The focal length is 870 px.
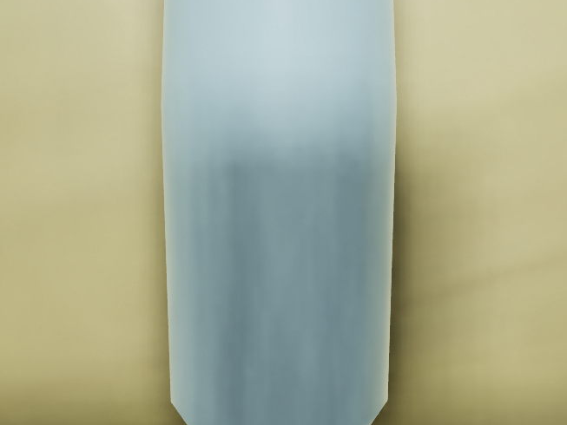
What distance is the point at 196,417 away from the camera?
80mm

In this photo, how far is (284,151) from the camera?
0.072 m

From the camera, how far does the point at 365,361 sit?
0.260 ft

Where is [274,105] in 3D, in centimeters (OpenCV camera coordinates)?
(-0.1, -0.9, 7.1)

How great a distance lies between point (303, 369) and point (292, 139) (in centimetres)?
2.0

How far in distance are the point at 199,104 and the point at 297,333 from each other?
2.1 centimetres

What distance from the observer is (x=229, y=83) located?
0.236ft

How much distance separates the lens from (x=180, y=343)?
0.081 meters

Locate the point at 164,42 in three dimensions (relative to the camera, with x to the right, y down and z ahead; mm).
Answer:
(-11, -15, 78)

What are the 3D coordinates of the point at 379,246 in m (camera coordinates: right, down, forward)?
(0.009, 0.003, 0.079)

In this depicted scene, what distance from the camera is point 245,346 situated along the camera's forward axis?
0.249ft

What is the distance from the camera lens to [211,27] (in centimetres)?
7.2

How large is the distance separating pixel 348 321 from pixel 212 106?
22 millimetres

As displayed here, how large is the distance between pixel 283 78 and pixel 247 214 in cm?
1.2

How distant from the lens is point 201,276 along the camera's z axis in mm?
77

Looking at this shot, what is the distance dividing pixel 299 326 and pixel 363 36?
26 millimetres

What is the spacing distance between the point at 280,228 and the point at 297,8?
18 millimetres

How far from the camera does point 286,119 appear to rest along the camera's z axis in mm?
71
